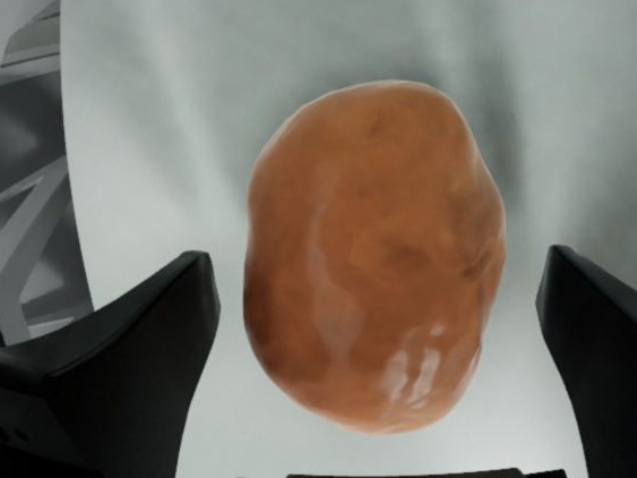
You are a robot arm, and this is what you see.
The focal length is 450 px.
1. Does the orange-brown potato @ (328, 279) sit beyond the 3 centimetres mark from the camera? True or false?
true
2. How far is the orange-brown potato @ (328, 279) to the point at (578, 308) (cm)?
5.9 centimetres
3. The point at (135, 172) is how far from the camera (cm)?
13.9 centimetres
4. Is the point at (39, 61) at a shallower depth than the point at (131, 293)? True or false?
false
